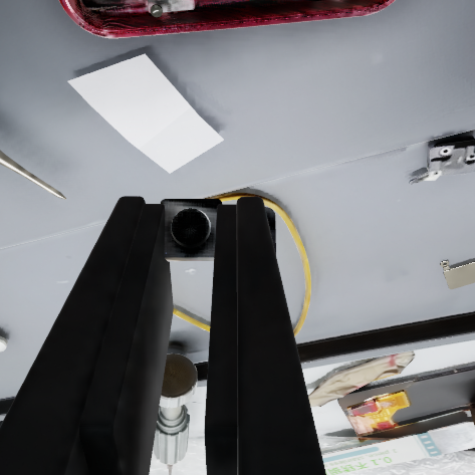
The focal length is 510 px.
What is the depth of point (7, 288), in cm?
16.6
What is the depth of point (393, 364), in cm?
19.7
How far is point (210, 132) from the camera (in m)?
0.119
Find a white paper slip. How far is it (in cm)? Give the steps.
Position in the image: (142, 89)
Opposite edges: (106, 67), (191, 160)
Span in the image = √((191 − 106)² + (160 − 67)²) = 126 px
Real span ≈ 2.9 cm
Distance from the camera = focal length × real span ÷ span in the image = 510 × 2.9 ÷ 126 = 11.7 cm
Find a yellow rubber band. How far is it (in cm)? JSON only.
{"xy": [303, 256], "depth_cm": 15.2}
